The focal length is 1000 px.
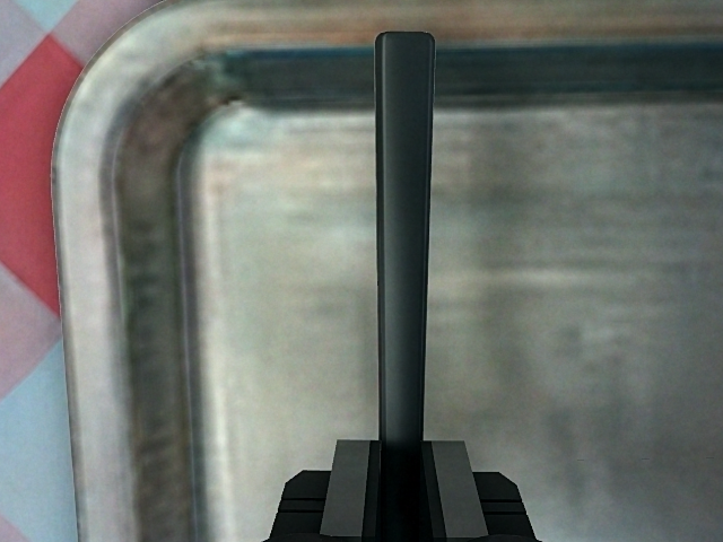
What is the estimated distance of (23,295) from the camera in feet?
0.651

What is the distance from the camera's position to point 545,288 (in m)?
0.192

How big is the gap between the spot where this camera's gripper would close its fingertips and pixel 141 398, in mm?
62

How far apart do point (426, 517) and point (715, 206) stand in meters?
0.092

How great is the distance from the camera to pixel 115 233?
7.05 inches

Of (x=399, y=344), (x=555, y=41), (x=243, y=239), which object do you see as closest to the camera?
(x=399, y=344)

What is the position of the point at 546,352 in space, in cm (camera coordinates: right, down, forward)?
(3.6, 1.6, 19.4)

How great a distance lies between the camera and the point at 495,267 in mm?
191

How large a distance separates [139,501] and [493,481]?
0.249ft

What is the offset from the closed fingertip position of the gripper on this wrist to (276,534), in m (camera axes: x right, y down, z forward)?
(-0.017, -0.003, -0.021)

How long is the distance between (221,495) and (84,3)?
0.322ft

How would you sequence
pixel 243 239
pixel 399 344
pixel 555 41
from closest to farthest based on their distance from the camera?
pixel 399 344, pixel 555 41, pixel 243 239

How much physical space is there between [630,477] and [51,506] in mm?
117

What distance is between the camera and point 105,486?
0.611ft

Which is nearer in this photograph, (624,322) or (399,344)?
(399,344)

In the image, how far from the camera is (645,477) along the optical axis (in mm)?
198

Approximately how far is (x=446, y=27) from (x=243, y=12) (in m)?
0.035

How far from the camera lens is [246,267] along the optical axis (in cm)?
19.3

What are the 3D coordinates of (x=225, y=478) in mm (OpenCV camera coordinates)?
(-27, 41, 200)

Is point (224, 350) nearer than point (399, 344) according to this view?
No

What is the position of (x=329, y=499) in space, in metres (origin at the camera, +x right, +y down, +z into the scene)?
(-0.004, 0.029, 0.129)

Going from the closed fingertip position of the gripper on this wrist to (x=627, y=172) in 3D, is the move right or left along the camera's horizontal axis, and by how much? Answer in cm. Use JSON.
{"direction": "right", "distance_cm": 4.4}

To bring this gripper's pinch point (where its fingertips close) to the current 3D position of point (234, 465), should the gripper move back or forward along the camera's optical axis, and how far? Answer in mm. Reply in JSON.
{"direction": "forward", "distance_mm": 50}

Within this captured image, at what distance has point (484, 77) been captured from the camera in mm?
180

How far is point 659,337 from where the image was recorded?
193 millimetres

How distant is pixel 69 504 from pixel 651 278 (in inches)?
4.91
